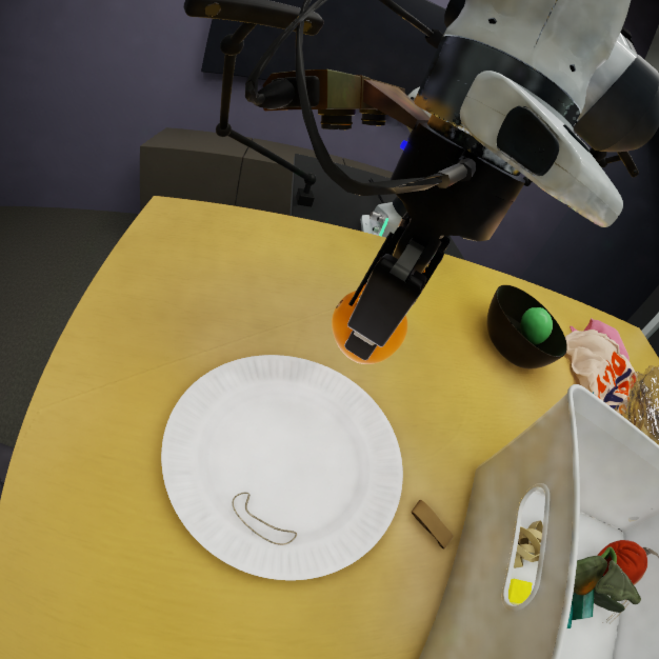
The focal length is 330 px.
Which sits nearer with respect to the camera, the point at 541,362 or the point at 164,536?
the point at 164,536

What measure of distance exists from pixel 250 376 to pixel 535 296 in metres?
0.73

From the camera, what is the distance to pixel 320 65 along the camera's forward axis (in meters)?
1.43

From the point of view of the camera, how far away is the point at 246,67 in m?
1.39

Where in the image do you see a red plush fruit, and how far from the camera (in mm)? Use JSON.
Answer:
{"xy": [618, 553], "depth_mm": 222}

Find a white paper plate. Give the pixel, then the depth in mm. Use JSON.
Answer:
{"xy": [280, 456], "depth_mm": 288}

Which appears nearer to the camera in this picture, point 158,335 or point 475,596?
point 475,596

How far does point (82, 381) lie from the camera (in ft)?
0.87

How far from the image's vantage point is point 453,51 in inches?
4.26

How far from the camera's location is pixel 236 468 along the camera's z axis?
26.6 cm

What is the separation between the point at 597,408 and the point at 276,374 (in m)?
0.34

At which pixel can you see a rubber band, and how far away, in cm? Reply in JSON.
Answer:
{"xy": [438, 531], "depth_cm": 26.5}

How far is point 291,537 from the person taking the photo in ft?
0.77

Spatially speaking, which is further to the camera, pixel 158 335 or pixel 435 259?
pixel 158 335

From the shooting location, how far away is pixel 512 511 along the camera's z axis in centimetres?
21.8

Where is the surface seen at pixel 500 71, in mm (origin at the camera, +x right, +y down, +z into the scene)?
(76, -114, 98)

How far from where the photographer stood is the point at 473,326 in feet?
1.73

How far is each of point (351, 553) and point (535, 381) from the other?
1.422 ft

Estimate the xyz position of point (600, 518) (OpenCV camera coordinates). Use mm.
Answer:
(407, 285, 307)

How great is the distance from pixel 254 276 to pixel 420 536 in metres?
0.39

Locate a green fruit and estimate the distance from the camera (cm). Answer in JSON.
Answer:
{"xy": [532, 328], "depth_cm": 49.6}
